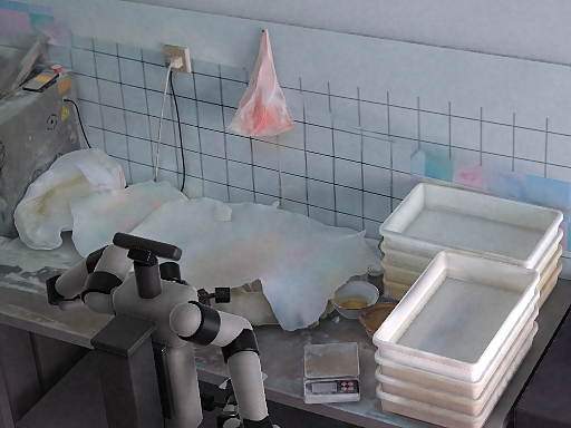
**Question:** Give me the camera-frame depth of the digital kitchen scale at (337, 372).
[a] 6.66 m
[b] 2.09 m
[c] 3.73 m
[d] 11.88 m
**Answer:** c

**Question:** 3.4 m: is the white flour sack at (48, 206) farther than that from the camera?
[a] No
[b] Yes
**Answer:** b

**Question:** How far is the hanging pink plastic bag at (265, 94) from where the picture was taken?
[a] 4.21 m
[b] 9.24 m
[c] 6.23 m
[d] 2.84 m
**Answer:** a

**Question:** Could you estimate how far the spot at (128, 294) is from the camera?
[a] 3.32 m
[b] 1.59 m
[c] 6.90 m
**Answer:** a

